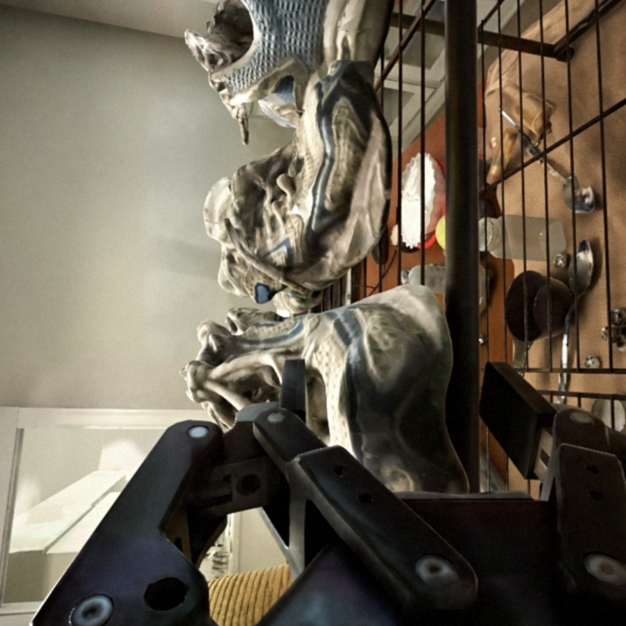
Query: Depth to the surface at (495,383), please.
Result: 15.5 centimeters.
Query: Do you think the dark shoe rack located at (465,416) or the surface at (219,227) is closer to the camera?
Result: The dark shoe rack located at (465,416).
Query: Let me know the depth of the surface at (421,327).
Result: 15.8 centimeters.
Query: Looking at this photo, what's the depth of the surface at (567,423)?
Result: 11.8 centimeters.
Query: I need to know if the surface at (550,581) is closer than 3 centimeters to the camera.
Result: No.
